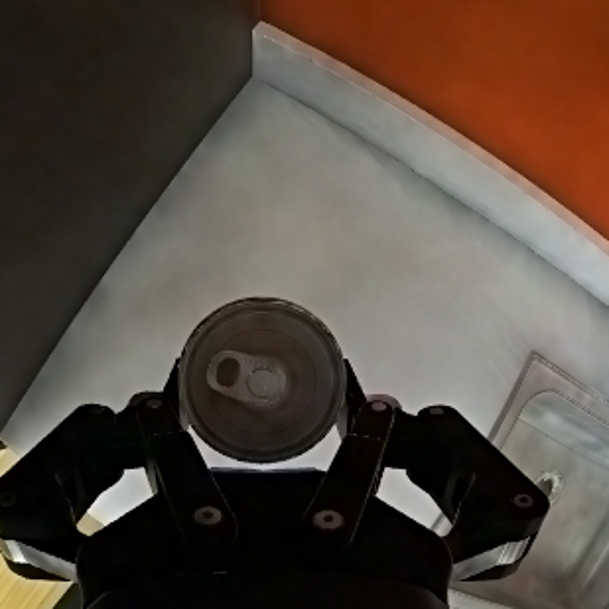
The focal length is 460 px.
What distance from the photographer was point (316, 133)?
1.850 feet

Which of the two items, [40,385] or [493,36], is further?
[40,385]

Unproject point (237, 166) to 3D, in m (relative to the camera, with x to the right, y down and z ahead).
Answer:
(-0.084, -0.172, 0.549)

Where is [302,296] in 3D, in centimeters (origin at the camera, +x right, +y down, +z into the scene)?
(-0.2, -0.9, 54.5)

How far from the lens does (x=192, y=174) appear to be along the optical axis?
21.33 inches

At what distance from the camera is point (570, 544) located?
0.67 meters

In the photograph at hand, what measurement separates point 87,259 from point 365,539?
44.1cm

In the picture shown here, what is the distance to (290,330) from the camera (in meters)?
0.15

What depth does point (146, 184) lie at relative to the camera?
474 millimetres

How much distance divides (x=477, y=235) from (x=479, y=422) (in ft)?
0.80

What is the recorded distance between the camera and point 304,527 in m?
0.09

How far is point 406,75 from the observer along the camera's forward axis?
0.43 m

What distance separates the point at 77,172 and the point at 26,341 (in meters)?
0.21

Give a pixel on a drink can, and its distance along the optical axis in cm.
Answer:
(245, 395), 14.2 cm

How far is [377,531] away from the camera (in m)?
0.10

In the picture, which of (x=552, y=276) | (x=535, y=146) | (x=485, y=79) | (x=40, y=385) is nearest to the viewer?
(x=485, y=79)

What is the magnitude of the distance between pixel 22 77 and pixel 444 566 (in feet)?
0.96

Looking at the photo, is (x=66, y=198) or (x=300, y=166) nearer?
(x=66, y=198)
